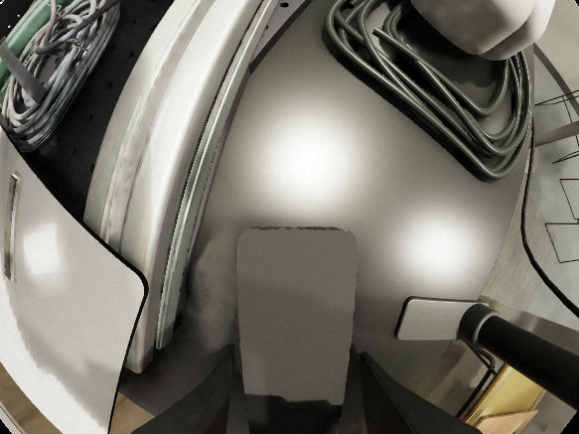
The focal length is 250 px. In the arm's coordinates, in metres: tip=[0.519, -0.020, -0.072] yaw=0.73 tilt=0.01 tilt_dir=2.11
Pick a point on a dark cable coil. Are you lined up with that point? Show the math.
Dark cable coil: pixel (399, 86)
Going straight down, the gripper lands at: (295, 347)
Offset right in the image ≈ 0.061 m
Offset up in the image ≈ 0.151 m
Image right, in the arm's axes = (cos(yaw), sin(yaw)) = (cos(0.73), sin(0.73)) = (0.745, 0.667)
Image up, in the arm's axes = (-sin(yaw), cos(yaw)) = (-0.667, 0.745)
Move = offset right × image right + offset up × image up = 0.061 × (0.745, 0.667) + 0.151 × (-0.667, 0.745) = (-0.055, 0.153) m
New position = tip + move = (0.519, -0.020) + (-0.055, 0.153) = (0.464, 0.133) m
Length of the move = √((-0.055)² + 0.153²) = 0.163 m
Lined up (within 0.02 m)? 0.163 ≥ 0.02, so no
